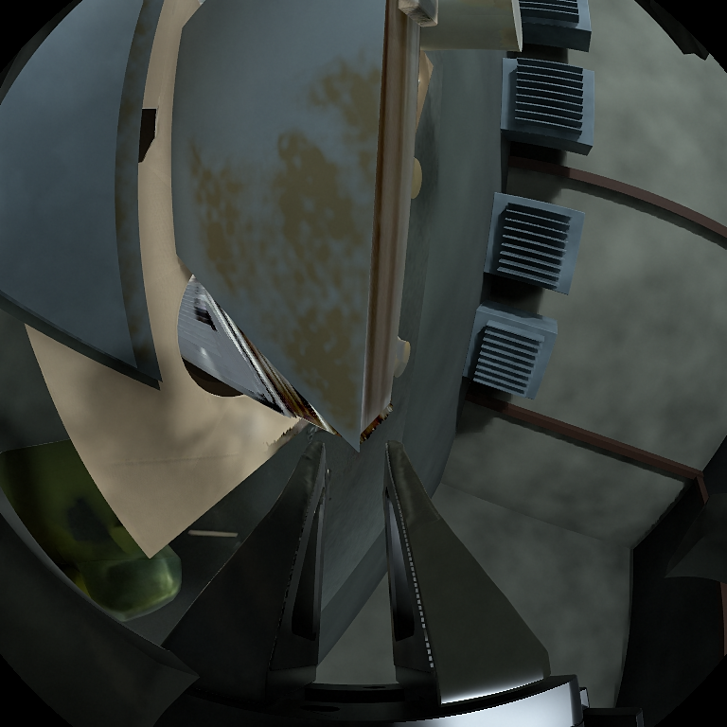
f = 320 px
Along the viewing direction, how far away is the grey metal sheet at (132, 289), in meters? About 0.114 meters.
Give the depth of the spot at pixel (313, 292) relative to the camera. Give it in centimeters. 12.7 centimeters or so.
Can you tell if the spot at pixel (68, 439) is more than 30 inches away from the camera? No
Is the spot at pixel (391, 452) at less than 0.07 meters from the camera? No
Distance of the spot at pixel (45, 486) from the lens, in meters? Maybe 0.303 meters.
